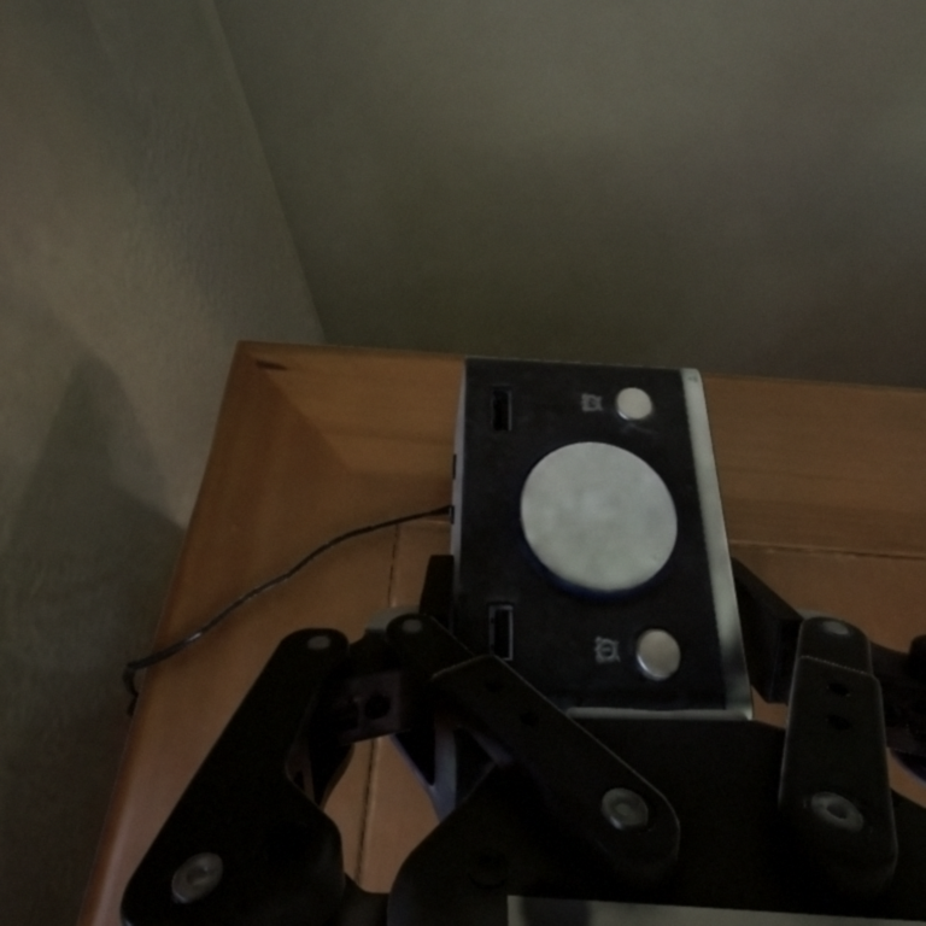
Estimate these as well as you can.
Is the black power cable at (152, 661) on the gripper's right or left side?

Pretty sure it's left.

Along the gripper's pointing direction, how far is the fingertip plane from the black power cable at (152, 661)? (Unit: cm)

Roughly 0.6 centimetres ahead of the tips.

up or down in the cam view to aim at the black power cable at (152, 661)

Down, in the camera frame.

